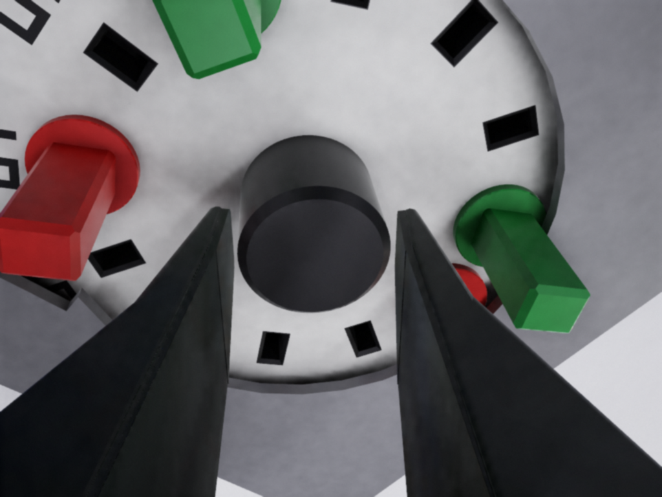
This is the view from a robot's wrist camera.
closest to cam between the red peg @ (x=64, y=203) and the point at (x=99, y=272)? The red peg @ (x=64, y=203)
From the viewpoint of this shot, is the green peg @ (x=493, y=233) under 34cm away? Yes
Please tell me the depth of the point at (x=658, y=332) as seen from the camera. 24.8cm
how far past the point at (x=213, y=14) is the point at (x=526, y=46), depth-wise 4.6cm
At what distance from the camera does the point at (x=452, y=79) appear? 13.9cm
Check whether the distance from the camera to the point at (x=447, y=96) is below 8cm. No
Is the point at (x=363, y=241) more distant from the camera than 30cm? No
